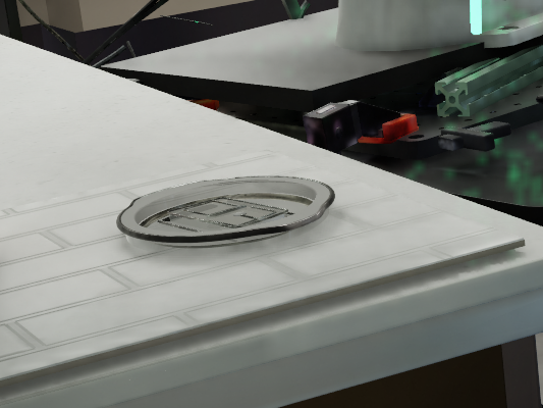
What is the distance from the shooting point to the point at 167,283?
0.626 m

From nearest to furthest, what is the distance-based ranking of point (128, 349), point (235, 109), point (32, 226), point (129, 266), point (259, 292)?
point (128, 349)
point (259, 292)
point (129, 266)
point (32, 226)
point (235, 109)

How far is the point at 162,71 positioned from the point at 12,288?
0.666m

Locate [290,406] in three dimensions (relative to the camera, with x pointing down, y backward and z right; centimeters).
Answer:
(7.1, -59.9, 0.7)

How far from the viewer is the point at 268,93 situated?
1.192 m

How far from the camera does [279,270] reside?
62.3cm

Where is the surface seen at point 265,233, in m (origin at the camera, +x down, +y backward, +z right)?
(0.011, -0.652, -0.002)

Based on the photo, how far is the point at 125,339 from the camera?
57.0 cm

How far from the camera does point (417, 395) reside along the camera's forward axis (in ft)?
2.033

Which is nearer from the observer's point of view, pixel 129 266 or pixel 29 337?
pixel 29 337

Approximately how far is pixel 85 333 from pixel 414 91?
0.750 metres

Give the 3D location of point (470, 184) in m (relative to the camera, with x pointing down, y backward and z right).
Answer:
(-0.012, -1.065, 0.124)

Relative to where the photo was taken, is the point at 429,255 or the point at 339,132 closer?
the point at 429,255

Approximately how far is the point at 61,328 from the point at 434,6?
2.350 ft

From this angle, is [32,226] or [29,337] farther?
[32,226]

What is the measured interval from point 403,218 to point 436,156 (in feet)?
1.573

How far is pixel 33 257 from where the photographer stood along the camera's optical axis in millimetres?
683

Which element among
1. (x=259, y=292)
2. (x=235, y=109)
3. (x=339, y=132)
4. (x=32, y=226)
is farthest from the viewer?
(x=235, y=109)

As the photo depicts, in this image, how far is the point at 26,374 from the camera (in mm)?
551

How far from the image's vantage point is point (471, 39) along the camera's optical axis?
1.254 meters

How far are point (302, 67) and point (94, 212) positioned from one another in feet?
1.707

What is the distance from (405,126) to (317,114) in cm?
8.6

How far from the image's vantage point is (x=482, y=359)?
0.628 metres
